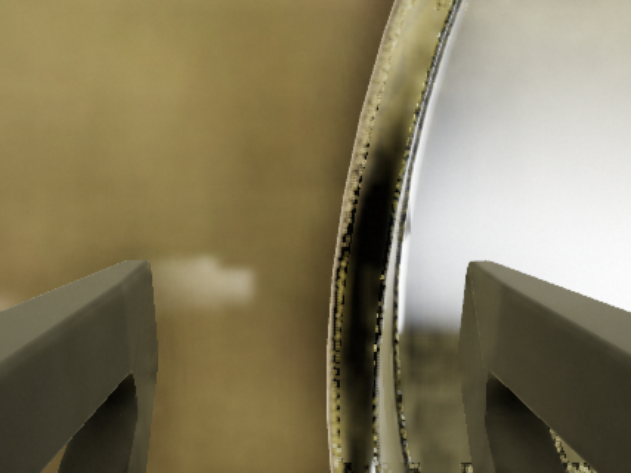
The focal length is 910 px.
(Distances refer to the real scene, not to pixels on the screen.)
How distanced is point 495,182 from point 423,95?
3.2 cm

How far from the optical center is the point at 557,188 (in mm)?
123

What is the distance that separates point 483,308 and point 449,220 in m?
0.031

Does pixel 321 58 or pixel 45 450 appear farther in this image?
pixel 321 58

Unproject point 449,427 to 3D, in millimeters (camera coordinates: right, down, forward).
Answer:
(20, 28, 133)

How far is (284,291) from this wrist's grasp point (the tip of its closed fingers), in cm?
2.5

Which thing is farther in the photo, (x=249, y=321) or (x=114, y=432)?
(x=249, y=321)

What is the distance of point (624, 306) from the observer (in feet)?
0.420

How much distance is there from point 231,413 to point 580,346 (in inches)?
3.06

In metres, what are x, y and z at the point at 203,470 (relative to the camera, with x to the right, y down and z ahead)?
(-0.017, 0.036, 0.137)

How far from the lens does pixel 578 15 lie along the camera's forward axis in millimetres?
117

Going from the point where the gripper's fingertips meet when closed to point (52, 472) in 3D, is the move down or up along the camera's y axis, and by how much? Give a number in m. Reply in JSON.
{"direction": "down", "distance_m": 0.027}

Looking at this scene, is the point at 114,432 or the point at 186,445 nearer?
the point at 114,432

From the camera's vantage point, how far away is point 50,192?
0.126 m

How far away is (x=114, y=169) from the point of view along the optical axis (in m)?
0.126

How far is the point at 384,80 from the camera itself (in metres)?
0.094

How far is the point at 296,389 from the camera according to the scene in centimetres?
13.5

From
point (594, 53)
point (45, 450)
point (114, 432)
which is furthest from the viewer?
point (594, 53)

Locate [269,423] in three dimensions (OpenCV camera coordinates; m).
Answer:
(-0.007, 0.028, 0.136)

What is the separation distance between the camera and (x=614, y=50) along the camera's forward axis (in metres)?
0.118

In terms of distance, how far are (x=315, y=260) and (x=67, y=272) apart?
0.117 ft

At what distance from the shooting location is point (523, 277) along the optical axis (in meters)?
0.090

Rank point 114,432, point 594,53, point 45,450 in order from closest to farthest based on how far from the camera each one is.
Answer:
point 45,450, point 114,432, point 594,53

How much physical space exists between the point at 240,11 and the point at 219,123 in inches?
0.60

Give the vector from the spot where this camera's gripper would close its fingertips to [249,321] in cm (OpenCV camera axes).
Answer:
(-0.9, 0.4, 2.5)

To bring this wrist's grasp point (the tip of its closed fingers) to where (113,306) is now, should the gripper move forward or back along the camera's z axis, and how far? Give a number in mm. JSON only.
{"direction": "back", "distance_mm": 25}

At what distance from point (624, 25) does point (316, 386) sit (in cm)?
6.5
